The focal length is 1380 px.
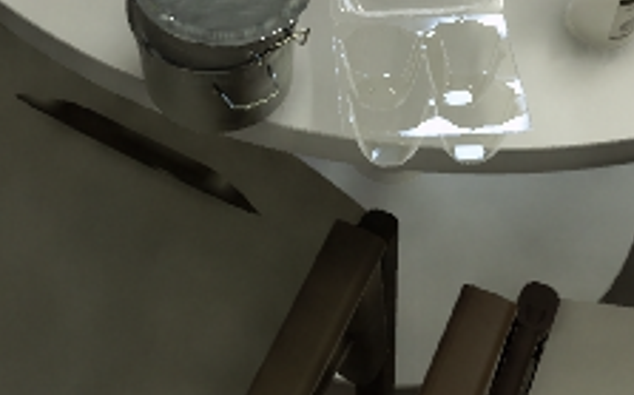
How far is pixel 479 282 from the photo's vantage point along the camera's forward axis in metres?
1.55

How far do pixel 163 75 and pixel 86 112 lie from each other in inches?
17.11

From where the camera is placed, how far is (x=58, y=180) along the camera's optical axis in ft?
3.82

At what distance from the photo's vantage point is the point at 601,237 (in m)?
1.59

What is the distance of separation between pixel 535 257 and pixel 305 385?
0.76m

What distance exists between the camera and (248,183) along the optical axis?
1.14m

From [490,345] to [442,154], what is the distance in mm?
138

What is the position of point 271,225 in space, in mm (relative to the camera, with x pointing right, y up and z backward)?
(-37, -23, -1126)

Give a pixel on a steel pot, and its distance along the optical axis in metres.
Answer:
(245, 95), 0.768 metres

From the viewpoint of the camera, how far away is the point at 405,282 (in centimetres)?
155.3

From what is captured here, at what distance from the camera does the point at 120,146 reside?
1.16m

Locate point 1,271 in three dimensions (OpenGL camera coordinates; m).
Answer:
(-0.263, -0.062, -1.140)

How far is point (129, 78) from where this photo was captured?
0.82 m

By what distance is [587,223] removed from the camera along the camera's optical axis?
159.7 cm
